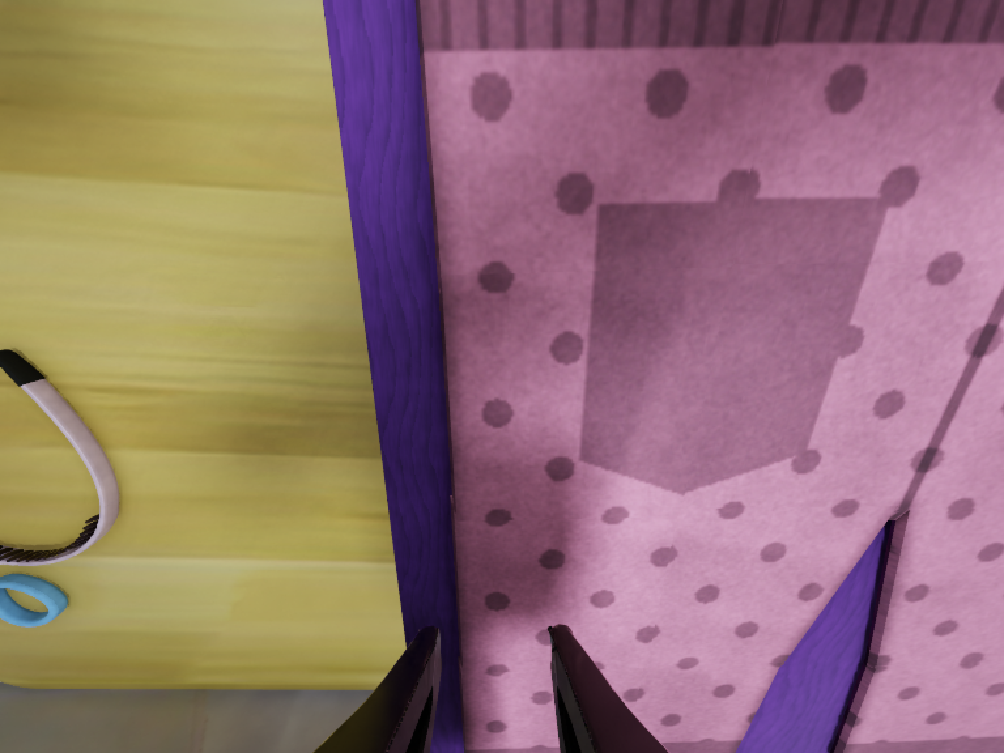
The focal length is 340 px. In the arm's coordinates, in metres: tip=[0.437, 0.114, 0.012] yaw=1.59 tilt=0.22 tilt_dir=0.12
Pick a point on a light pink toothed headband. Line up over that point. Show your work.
Light pink toothed headband: at (110, 497)
Going straight down, the gripper lands at: (495, 590)
Gap right in the image ≈ -0.233 m
Gap up in the image ≈ -0.032 m (measured in the arm's xy plane; from this camera angle, the point appears above the landing spot)
Image right, in the arm's axes = (cos(yaw), sin(yaw)) = (cos(1.59), sin(1.59)) = (-0.019, 1.000)
Image up, in the arm's axes = (-sin(yaw), cos(yaw)) = (-1.000, -0.019)
Move = gap right × image right + gap up × image up = -0.233 × (-0.019, 1.000) + (-0.032) × (-1.000, -0.019) = (0.036, -0.232) m
Goal = tip + move = (0.437, 0.114) + (0.036, -0.232) = (0.473, -0.118) m
Length of the move = √(0.036² + (-0.232)²) = 0.235 m
Lined up before the move (within 0.02 m)? 0.235 ≥ 0.02, so no
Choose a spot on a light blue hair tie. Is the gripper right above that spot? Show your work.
Light blue hair tie: at (47, 598)
Going straight down, the gripper lands at: (495, 590)
Gap right in the image ≈ -0.301 m
Gap up in the image ≈ -0.110 m
Image right, in the arm's axes = (cos(yaw), sin(yaw)) = (cos(1.59), sin(1.59)) = (-0.019, 1.000)
Image up, in the arm's axes = (-sin(yaw), cos(yaw)) = (-1.000, -0.019)
Move = gap right × image right + gap up × image up = -0.301 × (-0.019, 1.000) + (-0.110) × (-1.000, -0.019) = (0.116, -0.299) m
Goal = tip + move = (0.437, 0.114) + (0.116, -0.299) = (0.553, -0.185) m
Length of the move = √(0.116² + (-0.299)²) = 0.321 m
Lined up (within 0.02 m)? 0.321 ≥ 0.02, so no
